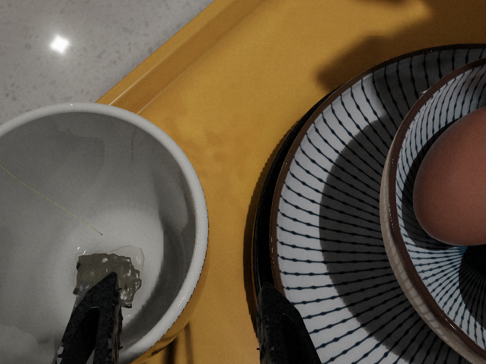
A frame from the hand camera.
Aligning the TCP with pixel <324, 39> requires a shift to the right.
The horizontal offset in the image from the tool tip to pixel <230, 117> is 24 mm right.
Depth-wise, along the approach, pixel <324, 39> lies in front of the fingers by 192 mm.
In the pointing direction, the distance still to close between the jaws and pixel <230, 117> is 156 mm.
